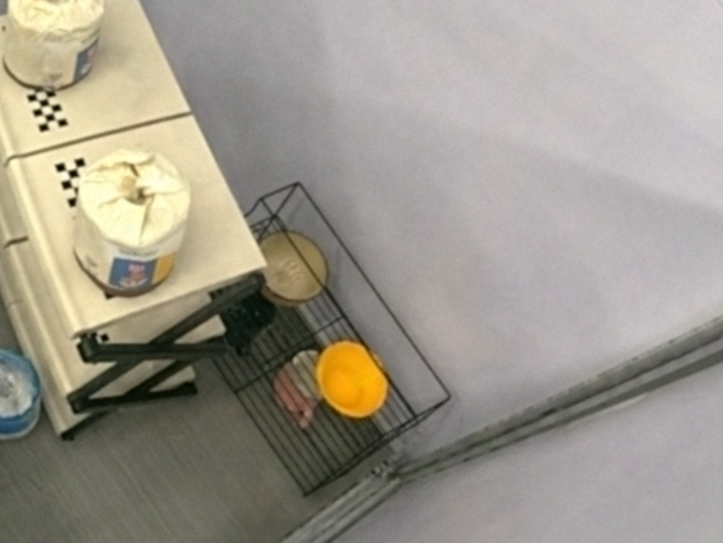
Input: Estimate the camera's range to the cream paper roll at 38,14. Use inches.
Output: about 30.4 inches
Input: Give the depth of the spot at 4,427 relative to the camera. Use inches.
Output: about 39.8 inches
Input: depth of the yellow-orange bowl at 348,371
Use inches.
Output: about 47.4 inches
